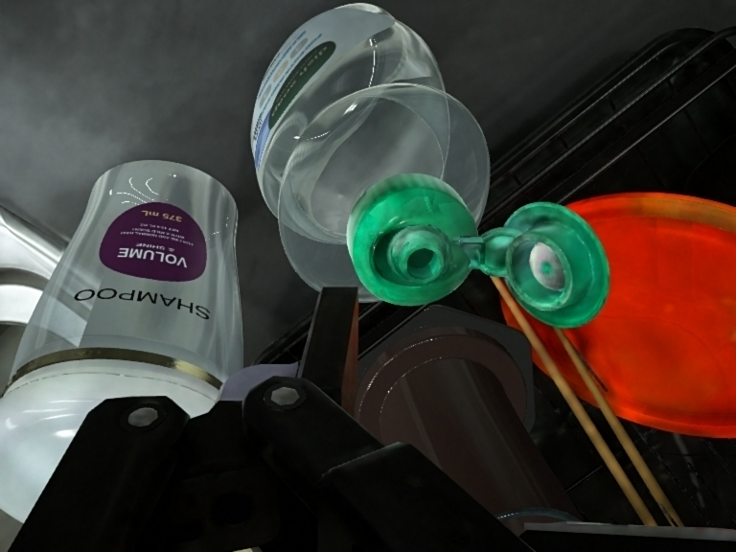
Is point x=666, y=39 located more distant from the camera compared to the black dish rack seen at x=609, y=155?
a) No
b) Yes
b) Yes
Find the distance between point x=40, y=530 and the black dish rack seen at x=609, y=155.
a) 9.8 in
b) 5.2 in
a) 9.8 in
What's the distance from my viewpoint to the wooden chopstick seen at x=580, y=409?
a) 10.1 in
b) 28.0 in
c) 16.8 in
d) 6.0 in
c) 16.8 in
Check: point x=291, y=519 nearer than 6.4 in to camera?
a) Yes
b) No
a) Yes
Work out how far point x=119, y=141 is from the camera's viewpoint.
a) 15.1 in
b) 21.6 in
a) 15.1 in
So how far away from us is point x=40, y=530 in this picture?
a) 3.4 in
b) 1.7 in
a) 3.4 in
how far away is point x=696, y=226 from the wooden chopstick seen at x=580, y=409
a) 5.3 in
b) 18.5 in
c) 9.9 in
a) 5.3 in
